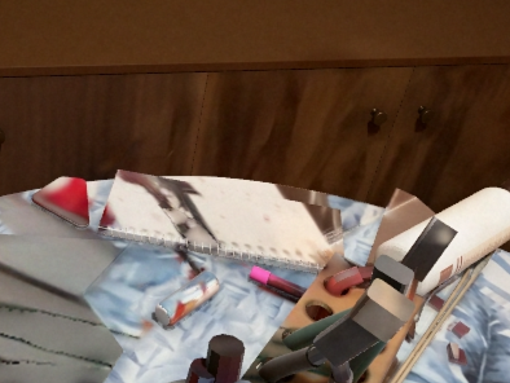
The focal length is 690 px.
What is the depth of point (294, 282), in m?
0.690
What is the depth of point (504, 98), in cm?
146.7
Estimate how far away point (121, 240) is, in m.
0.708
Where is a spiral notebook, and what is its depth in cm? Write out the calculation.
Position in the image: (218, 218)
Opposite edges: (107, 201), (342, 244)
Size in the image = √((342 − 107)² + (244 − 201)²) = 239 px
Real size ≈ 25.3 cm
Depth = focal length × real size / size in the image = 690 × 25.3 / 239 = 73.0 cm
